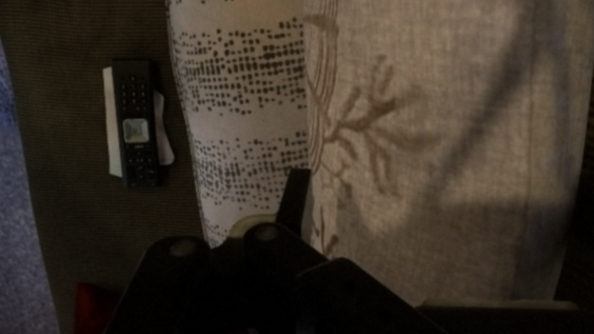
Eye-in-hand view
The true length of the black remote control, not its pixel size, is 0.194 m.
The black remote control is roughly 0.052 m across.
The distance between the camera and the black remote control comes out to 0.659 m.
